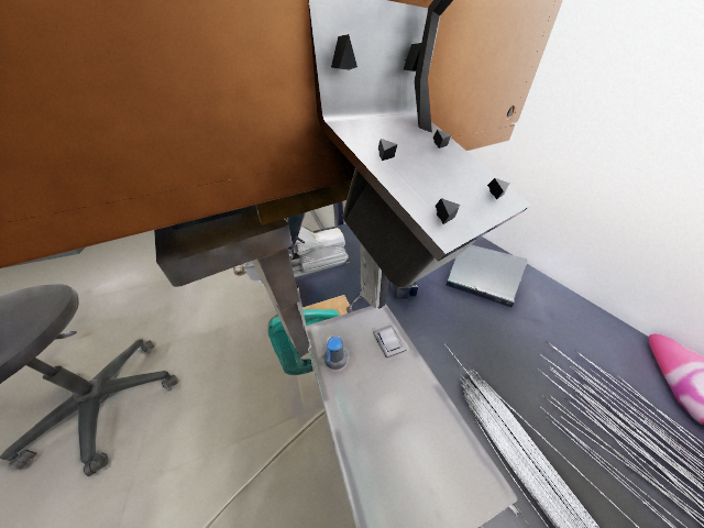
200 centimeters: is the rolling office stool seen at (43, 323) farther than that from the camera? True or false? false
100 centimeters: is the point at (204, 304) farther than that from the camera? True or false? true
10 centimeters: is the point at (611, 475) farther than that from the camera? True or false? true
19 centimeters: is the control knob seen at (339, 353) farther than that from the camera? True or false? false
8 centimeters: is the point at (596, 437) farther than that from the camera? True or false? true
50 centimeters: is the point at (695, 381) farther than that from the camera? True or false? false
